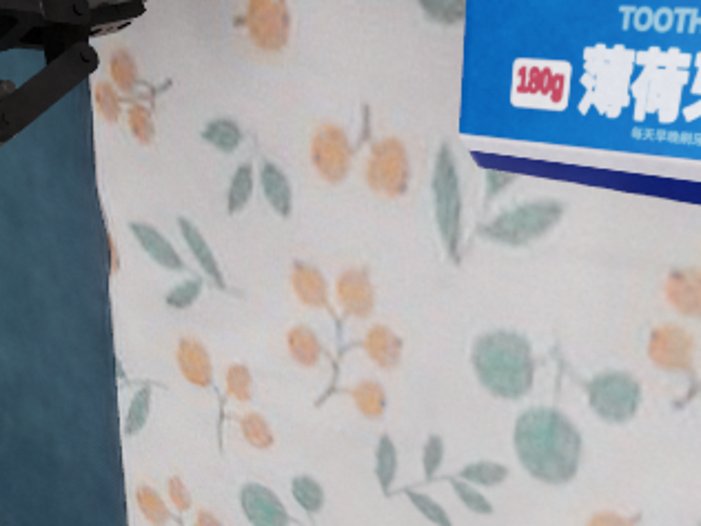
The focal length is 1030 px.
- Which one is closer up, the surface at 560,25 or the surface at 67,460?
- The surface at 560,25.
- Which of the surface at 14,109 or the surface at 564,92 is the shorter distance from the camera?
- The surface at 564,92.
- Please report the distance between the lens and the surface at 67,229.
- 22.6 in.
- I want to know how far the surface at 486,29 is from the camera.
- 11.3 in.
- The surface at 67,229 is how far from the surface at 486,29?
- 13.8 in.
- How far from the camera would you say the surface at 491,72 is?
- 11.4 in.
